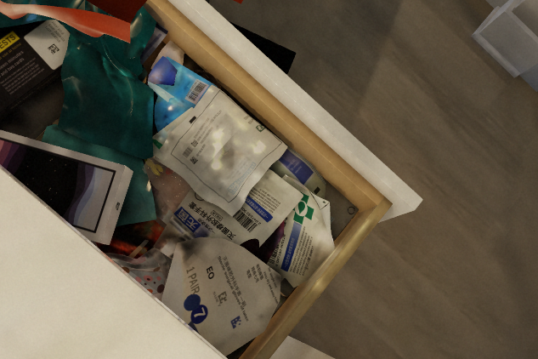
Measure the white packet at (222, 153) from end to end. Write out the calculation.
Physical size: about 12.4 cm
Endpoints: (183, 120), (257, 182)
Apparent size = sqrt((257 - 183)^2 + (182 - 120)^2) = 97 px
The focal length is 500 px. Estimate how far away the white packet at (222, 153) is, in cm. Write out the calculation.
Distance = focal length * physical size / apparent size = 500 * 12.4 / 97 = 63.9 cm
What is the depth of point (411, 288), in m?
1.510
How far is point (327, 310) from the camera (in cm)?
145.6
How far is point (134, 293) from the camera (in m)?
0.467
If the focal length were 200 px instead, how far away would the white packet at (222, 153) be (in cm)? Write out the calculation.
Distance = focal length * physical size / apparent size = 200 * 12.4 / 97 = 25.6 cm
